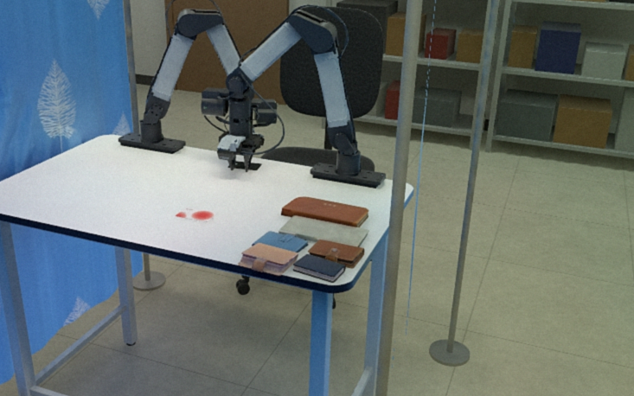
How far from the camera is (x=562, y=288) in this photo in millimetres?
2846

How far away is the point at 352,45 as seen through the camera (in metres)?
2.741

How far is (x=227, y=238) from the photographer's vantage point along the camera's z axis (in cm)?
154.2

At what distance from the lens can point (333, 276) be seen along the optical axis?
4.501 ft

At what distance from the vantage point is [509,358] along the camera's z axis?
239.6 cm

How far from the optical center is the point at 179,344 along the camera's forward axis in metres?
2.407

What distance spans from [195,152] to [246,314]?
0.799 metres

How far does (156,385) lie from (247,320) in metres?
0.459

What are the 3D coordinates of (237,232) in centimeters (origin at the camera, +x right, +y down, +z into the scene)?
(-18.1, 7.8, 157.2)

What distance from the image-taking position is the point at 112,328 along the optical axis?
2.480 m

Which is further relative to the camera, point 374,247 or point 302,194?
point 302,194

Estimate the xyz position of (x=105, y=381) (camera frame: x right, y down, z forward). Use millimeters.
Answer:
(-677, 589, 2212)

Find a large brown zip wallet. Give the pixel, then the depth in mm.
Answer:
(330, 215), 1620 mm

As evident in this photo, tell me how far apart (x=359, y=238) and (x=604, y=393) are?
3.998ft

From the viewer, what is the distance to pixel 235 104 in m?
1.821

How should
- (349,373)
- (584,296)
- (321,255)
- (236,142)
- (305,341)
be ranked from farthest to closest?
1. (584,296)
2. (305,341)
3. (349,373)
4. (236,142)
5. (321,255)

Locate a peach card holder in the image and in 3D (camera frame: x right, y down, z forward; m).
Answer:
[260, 253], at (-0.116, 0.116, 1.431)

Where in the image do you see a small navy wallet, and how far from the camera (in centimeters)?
(310,263), 141.6 centimeters

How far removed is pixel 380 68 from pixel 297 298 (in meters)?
0.966

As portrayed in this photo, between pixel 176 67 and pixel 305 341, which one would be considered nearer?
pixel 176 67

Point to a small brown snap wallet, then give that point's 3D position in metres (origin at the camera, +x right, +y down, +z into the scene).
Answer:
(336, 250), at (0.040, 0.111, 1.461)
